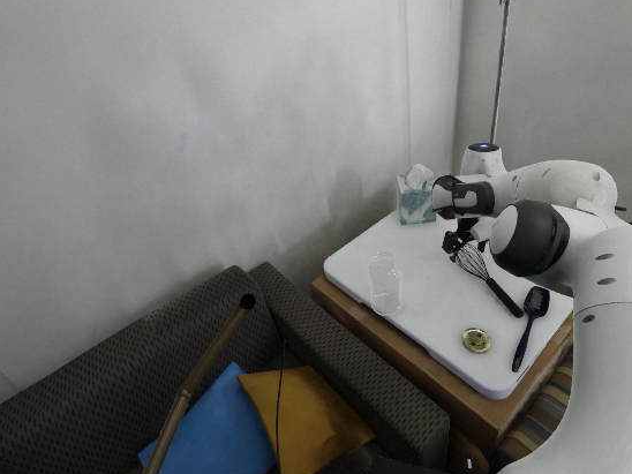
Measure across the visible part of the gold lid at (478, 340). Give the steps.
True span ≈ 6.7 cm
Edges: (461, 340), (491, 340)
Span in pixels = 491 − 461 = 30 px
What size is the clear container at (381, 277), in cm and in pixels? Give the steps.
True span ≈ 17.4 cm
Edges: (384, 250), (386, 315)
Span in pixels = √((386 − 384)² + (315 − 250)²) = 65 px
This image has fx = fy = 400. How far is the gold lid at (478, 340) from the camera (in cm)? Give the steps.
Depth = focal length × true span ÷ span in pixels = 400 × 6.7 ÷ 30 = 89.3 cm
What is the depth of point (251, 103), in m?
1.101
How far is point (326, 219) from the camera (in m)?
1.497
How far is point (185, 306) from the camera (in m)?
1.082
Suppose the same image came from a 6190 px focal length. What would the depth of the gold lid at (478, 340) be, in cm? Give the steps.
Depth = focal length × true span ÷ span in pixels = 6190 × 6.7 ÷ 30 = 1382.4 cm
